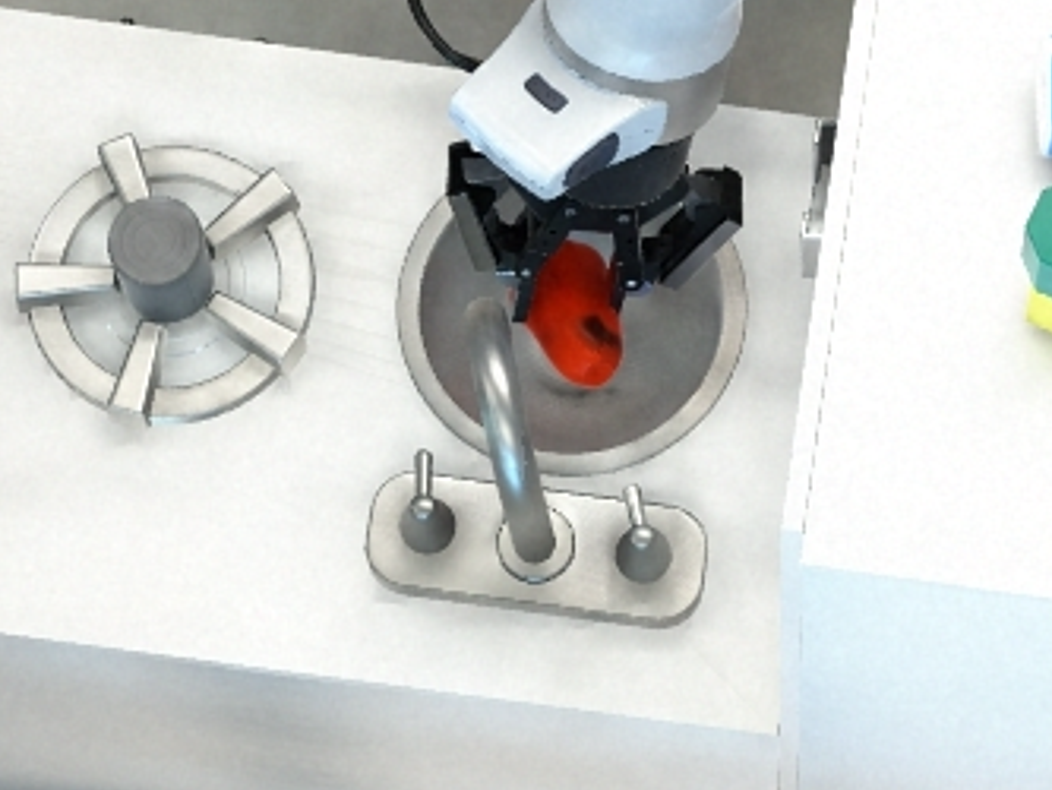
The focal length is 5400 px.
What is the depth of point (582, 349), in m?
2.509
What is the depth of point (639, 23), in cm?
231.5
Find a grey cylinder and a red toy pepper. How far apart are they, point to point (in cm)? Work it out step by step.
Grey cylinder: at (162, 244), depth ≈ 246.6 cm
Red toy pepper: at (579, 327), depth ≈ 251.1 cm
Difference in the image plane ≈ 19.2 cm
Depth difference = 251.1 − 246.6 = 4.5 cm
Straight-line distance = √(difference in the image plane² + depth difference²) = √(19.2² + 4.5²) = 19.7 cm
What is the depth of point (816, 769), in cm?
256.3
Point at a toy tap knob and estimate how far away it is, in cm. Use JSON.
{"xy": [434, 532], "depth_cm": 245.6}
